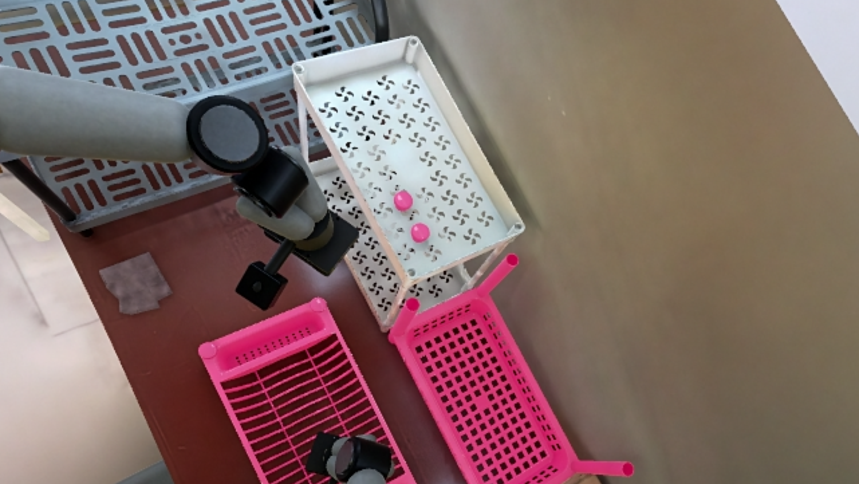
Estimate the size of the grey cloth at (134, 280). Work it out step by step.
Actual span ≈ 10.0 cm
Opposite edges: (124, 260), (149, 309)
Span in the image = √((149 - 124)² + (309 - 260)²) = 55 px
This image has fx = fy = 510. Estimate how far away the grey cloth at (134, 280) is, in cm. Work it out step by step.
Distance from the camera = focal length × actual span / span in the image = 510 × 10.0 / 55 = 92.7 cm
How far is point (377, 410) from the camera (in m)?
0.94
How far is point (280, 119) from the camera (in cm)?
102.5
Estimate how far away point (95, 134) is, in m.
0.39
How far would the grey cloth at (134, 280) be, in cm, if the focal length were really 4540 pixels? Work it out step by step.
Distance from the camera = focal length × actual span / span in the image = 4540 × 10.0 / 55 = 825.5 cm
